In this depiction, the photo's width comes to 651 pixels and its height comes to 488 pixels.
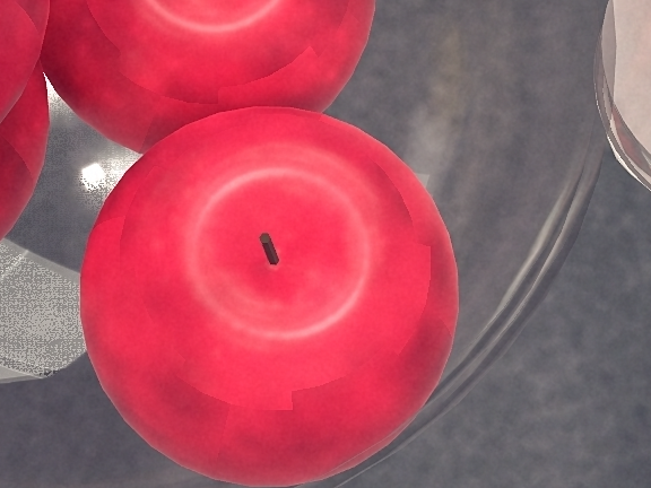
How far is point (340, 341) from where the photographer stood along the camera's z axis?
23.13 inches

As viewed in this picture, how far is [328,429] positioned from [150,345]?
1.34 inches

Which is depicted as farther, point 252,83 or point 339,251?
point 252,83

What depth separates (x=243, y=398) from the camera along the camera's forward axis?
588 millimetres

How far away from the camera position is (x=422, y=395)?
1.990 feet

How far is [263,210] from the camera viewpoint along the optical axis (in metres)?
0.596

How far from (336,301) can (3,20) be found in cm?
7.5

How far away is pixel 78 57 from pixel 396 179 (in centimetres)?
7.1

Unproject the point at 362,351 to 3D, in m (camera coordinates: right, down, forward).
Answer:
(0.006, 0.019, 0.589)

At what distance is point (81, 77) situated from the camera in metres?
0.639

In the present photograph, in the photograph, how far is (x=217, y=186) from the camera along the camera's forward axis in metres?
0.594

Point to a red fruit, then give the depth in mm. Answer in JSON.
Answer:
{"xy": [278, 256], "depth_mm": 598}

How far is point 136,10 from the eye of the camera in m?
0.628

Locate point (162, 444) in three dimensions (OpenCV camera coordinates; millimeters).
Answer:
(-29, 35, 606)

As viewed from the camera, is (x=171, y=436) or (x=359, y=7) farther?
(x=359, y=7)

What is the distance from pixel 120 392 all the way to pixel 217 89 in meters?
0.064

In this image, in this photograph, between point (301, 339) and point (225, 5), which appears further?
point (225, 5)

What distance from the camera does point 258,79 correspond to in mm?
633
